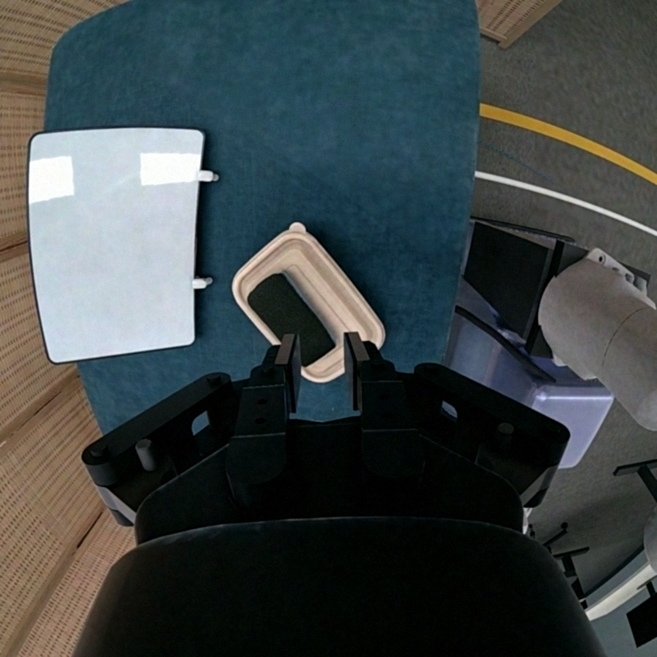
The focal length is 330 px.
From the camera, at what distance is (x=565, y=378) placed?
0.450 meters

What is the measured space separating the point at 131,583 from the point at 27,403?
44.94 inches

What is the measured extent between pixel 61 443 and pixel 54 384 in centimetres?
21.1

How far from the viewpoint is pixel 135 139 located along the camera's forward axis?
0.959 ft

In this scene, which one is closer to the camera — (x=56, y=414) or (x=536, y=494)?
(x=536, y=494)

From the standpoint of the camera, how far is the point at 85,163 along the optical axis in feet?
0.887

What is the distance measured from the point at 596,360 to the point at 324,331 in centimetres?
31.9

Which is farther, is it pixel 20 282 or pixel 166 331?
pixel 20 282

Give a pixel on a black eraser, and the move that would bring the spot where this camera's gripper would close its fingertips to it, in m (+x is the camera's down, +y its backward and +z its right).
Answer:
(268, 303), offset (-0.041, -0.207, -0.064)

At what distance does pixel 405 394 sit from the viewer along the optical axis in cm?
8.5

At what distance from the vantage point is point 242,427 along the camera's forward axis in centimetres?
7.3

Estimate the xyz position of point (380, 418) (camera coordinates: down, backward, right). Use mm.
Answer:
(21, -75, 12)

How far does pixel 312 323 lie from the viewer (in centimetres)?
36.6

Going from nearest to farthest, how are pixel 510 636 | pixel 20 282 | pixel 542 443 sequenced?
pixel 510 636 < pixel 542 443 < pixel 20 282

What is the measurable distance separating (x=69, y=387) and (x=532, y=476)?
1261mm

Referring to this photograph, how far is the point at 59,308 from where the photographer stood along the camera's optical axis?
1.039 feet

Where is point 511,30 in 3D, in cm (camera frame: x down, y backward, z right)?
(-93.8, -60.3, 57.5)

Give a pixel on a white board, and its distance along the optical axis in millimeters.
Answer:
(139, 223), 341 millimeters

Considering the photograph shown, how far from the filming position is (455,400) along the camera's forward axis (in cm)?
9.3
